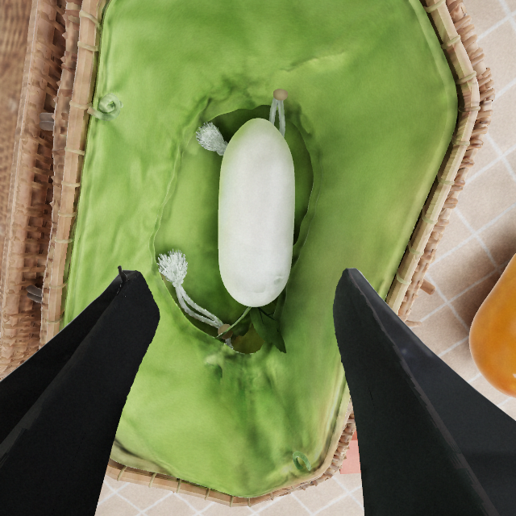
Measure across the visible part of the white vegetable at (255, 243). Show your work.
Physical size: about 14.0 cm
Edges: (253, 325), (259, 118)
Apparent size = sqrt((259 - 253)^2 + (325 - 118)^2) = 207 px
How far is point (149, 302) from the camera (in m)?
0.101
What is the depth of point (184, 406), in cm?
19.1
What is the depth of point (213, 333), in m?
0.260
